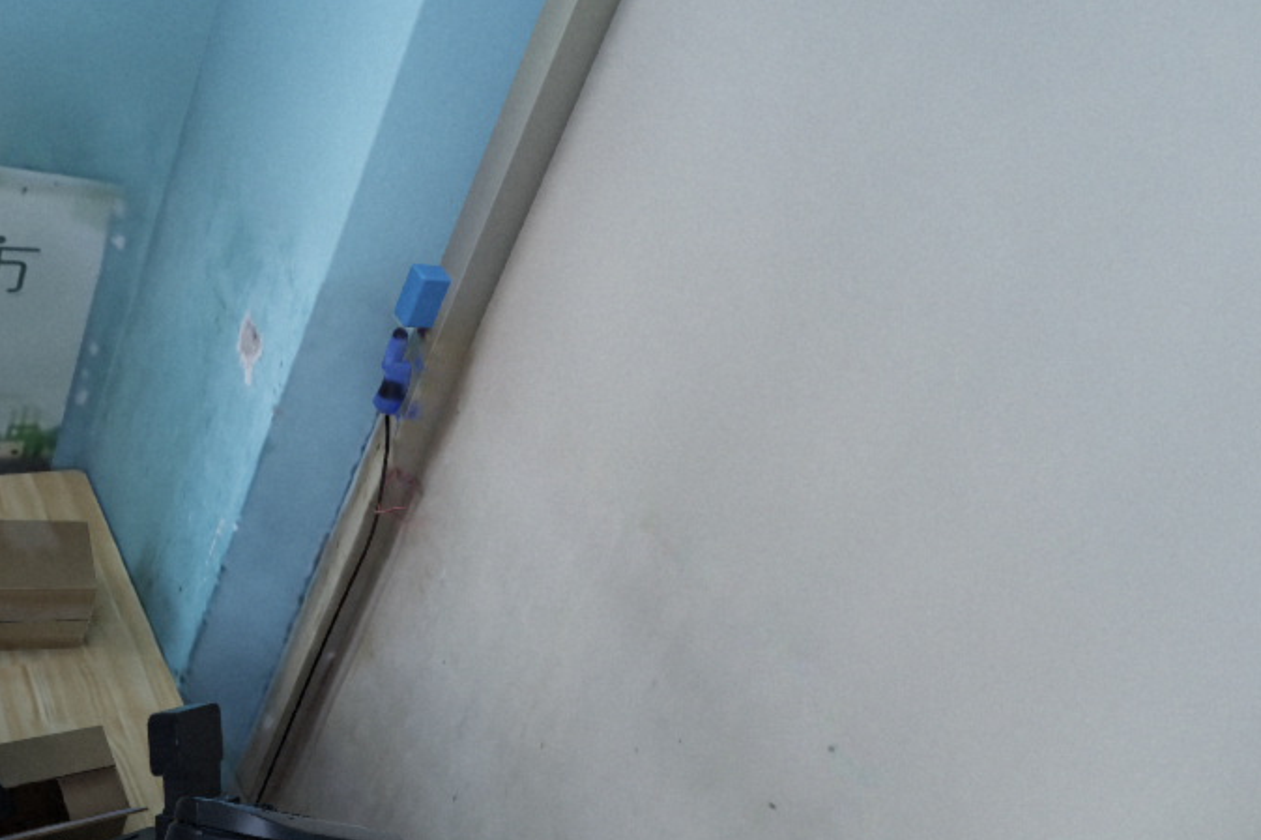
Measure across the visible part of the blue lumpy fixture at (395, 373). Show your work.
Real size ≈ 8.5 cm
Endpoints: (385, 415), (406, 331)
Apparent size = √((406 - 385)² + (415 - 331)²) = 87 px
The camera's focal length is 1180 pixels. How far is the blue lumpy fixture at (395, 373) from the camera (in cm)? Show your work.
Distance = focal length · real size / apparent size = 1180 · 8.5 / 87 = 115.3 cm
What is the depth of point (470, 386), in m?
1.153
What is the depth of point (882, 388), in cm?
81.2
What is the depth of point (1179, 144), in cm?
66.9
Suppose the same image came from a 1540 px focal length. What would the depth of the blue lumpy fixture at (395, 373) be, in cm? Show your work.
Distance = focal length · real size / apparent size = 1540 · 8.5 / 87 = 150.5 cm
